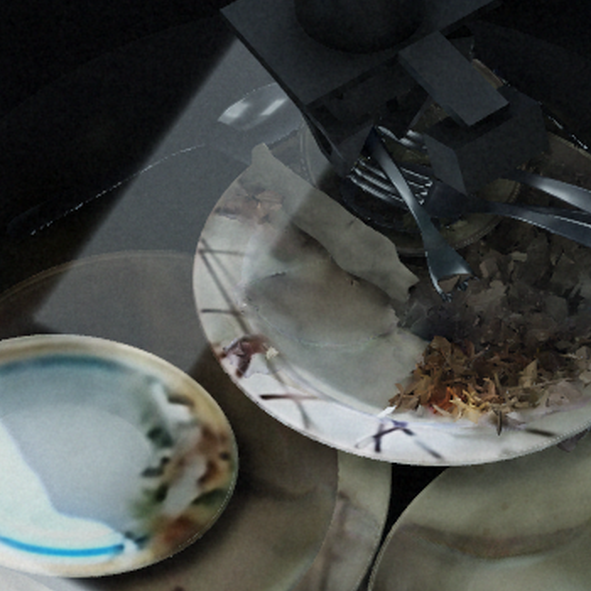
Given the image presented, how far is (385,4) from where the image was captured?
0.78m

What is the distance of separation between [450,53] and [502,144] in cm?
4.6

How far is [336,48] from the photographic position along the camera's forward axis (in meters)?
0.80

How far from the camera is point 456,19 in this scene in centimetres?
80.9

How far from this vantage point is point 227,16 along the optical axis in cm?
81.6

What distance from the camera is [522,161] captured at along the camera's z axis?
0.77 meters

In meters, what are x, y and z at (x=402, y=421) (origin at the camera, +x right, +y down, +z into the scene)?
(0.046, 0.054, 0.823)

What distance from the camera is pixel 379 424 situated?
2.690 feet

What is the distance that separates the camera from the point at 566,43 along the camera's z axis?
91.8cm

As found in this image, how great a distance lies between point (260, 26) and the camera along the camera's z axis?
0.81 m

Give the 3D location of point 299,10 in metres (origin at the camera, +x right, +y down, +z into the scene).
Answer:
(0.002, -0.119, 0.803)

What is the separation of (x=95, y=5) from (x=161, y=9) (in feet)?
0.12
